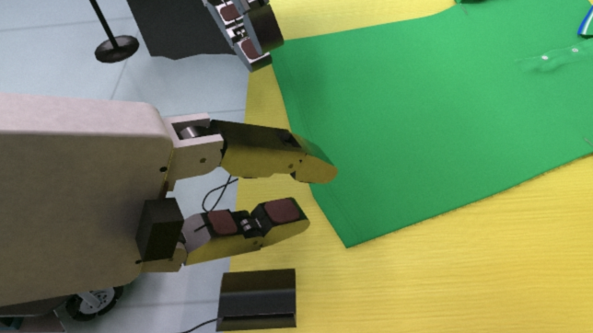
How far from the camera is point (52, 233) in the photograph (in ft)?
0.95

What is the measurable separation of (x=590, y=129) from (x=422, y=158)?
0.23 metres

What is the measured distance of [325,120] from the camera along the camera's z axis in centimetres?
62.1

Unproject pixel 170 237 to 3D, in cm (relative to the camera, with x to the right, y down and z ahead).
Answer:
(-9.0, 5.1, 31.1)

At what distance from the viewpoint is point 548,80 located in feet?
2.05

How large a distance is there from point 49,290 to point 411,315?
32.6 centimetres

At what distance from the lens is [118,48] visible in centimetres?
211.6

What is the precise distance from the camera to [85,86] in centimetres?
197.2

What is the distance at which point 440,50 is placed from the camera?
0.70 metres

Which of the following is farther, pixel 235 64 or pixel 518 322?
pixel 235 64

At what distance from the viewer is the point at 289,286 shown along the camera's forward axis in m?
0.47

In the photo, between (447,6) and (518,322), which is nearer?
(518,322)

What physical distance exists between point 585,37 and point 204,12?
60.04 inches

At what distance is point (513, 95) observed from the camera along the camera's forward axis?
61.3cm

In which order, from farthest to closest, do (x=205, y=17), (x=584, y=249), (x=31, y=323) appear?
(x=205, y=17) > (x=31, y=323) > (x=584, y=249)

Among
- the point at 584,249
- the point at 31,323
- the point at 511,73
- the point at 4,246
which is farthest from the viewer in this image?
the point at 31,323

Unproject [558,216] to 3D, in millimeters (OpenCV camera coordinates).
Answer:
(300, 57, 489)

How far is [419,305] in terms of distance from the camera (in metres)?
0.44

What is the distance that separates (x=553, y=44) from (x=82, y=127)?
2.301 feet

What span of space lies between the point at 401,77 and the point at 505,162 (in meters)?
0.21

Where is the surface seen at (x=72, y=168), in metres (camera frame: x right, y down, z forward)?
(-0.136, 0.001, 0.263)

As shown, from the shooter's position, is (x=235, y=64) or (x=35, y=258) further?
(x=235, y=64)

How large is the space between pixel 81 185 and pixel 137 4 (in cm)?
180.6
